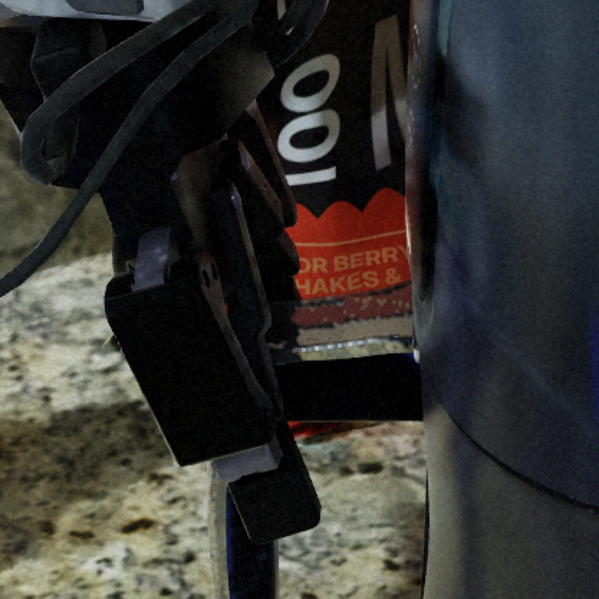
[request] Is the gap between the camera and the spot at (499, 104) smaller than 40 cm? Yes or no?
[reply] No.
[request] which one closer to camera, the spot at (362, 32) or the spot at (563, 428)?
[reply] The spot at (563, 428).
[request] Given the spot at (227, 19) and the spot at (356, 194), return the one farther from the camera.
[reply] The spot at (356, 194).
[request] distance camera the spot at (535, 119)
Measure in centimetres.
[reply] 77.7 cm.
[request] At what distance from the camera does the spot at (504, 239) appear, in centimetres?
[reply] 79.6 cm.
[request] Checking: how far is the spot at (504, 239) from the spot at (362, 32), in centimetres?
[reply] 32.3 cm.
